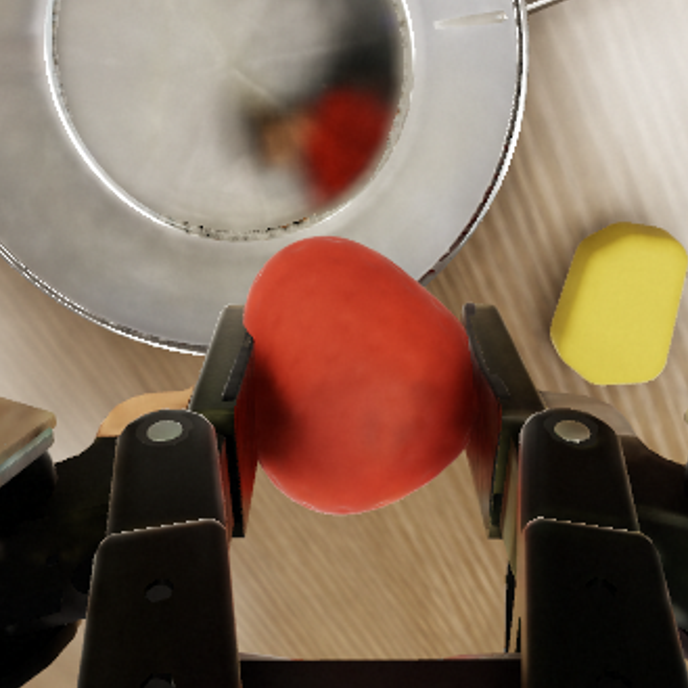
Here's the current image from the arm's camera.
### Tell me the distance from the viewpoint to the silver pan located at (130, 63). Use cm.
17.6 centimeters

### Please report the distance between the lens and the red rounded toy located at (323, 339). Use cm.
11.0 centimeters

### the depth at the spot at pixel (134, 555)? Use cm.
6.7 centimeters

